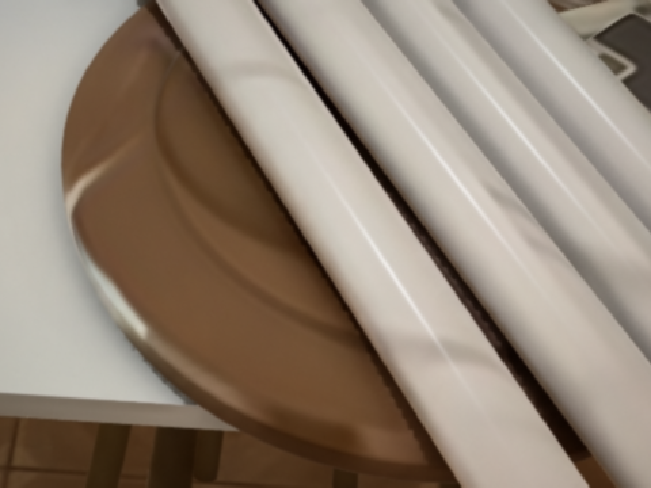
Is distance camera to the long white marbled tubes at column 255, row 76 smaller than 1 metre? Yes
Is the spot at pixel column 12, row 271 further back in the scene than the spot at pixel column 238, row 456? No
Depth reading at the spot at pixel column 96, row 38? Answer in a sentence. The camera sees the spot at pixel column 96, row 38 at a depth of 0.669 metres.
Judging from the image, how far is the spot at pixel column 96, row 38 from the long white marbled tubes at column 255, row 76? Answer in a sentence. The distance from the spot at pixel column 96, row 38 to the long white marbled tubes at column 255, row 76 is 0.128 metres.
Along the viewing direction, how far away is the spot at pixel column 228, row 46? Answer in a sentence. The distance from the camera to the spot at pixel column 228, row 46 is 0.588 metres.
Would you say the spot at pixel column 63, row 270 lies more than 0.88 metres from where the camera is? No
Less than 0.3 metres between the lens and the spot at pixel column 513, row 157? No
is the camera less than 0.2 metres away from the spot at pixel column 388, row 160 No
